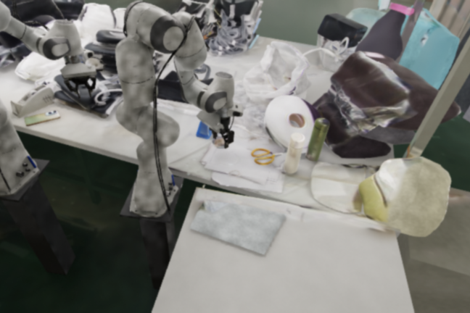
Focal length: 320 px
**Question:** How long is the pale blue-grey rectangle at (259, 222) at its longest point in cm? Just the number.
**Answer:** 31

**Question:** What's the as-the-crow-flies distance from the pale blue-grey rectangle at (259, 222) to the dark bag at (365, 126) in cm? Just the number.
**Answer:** 68

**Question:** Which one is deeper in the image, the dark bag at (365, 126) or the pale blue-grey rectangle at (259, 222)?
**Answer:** dark bag

